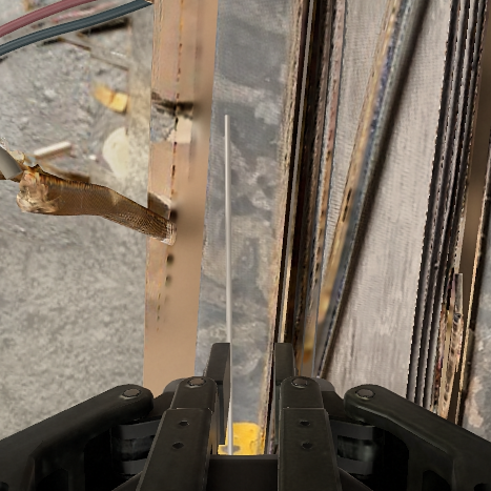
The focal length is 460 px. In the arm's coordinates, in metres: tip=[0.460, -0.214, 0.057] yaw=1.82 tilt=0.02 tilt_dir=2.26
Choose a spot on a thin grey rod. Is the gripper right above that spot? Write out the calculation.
Thin grey rod: at (227, 278)
Where the gripper would land: (251, 323)
Gap right in the image: about -0.013 m
Gap up in the image: about 0.024 m
Image right, in the arm's axes = (cos(yaw), sin(yaw)) = (cos(1.82), sin(1.82)) = (-0.247, 0.969)
Image up, in the arm's axes = (-sin(yaw), cos(yaw)) = (-0.969, -0.247)
Move = gap right * image right + gap up * image up = -0.013 * (-0.247, 0.969) + 0.024 * (-0.969, -0.247) = (-0.020, -0.019) m
New position = tip + move = (0.460, -0.214) + (-0.020, -0.019) = (0.440, -0.233) m
Distance to move = sqrt((-0.020)^2 + (-0.019)^2) = 0.028 m
Lined up (within 0.02 m)? 0.028 >= 0.02, so no
